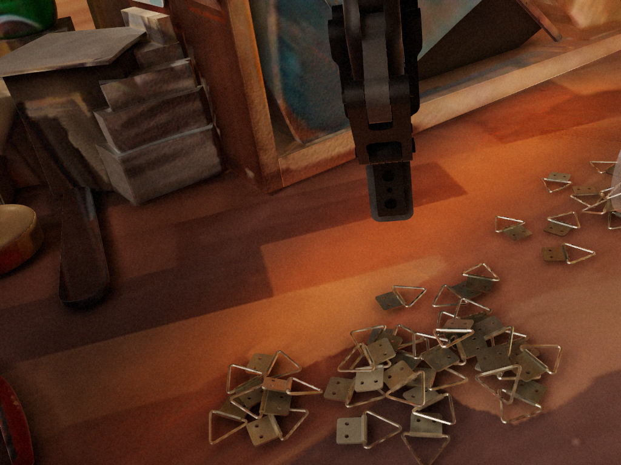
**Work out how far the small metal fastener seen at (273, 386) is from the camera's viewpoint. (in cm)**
30.5 cm

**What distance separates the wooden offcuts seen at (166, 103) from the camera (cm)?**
49.2 cm

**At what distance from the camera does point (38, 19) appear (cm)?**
63.7 cm

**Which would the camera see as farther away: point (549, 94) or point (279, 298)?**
Point (549, 94)

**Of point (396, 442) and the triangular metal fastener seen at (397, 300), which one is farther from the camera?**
The triangular metal fastener seen at (397, 300)

